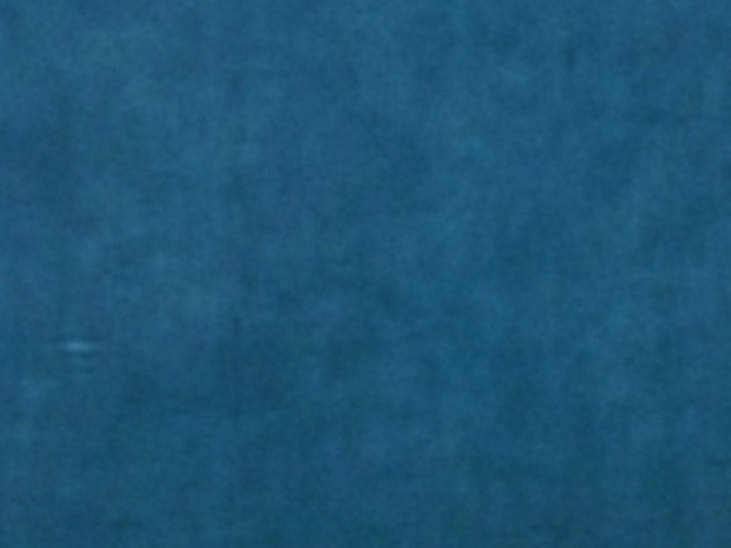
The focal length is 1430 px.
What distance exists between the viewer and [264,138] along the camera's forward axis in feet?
1.399

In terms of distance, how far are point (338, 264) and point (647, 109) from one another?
0.335 feet

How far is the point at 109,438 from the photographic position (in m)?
0.432

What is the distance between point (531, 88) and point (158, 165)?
0.113 meters

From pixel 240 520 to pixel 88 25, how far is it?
0.511ft

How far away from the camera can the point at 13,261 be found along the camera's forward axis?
42.8 centimetres

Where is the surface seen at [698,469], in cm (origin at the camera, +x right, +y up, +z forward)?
(10.1, -6.0, 43.6)

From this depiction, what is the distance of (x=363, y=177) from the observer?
42.8 cm

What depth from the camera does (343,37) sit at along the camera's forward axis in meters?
0.425

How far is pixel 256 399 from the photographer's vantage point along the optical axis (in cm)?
43.2

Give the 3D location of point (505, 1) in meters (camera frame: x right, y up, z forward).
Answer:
(0.041, 0.080, 0.425)

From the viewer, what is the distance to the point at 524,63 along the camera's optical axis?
1.398ft

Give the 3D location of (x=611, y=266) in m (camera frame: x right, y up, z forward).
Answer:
(0.074, 0.002, 0.431)

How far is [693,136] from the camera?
42.9 centimetres

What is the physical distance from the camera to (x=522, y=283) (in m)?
0.431

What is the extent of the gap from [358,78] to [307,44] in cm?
1.8
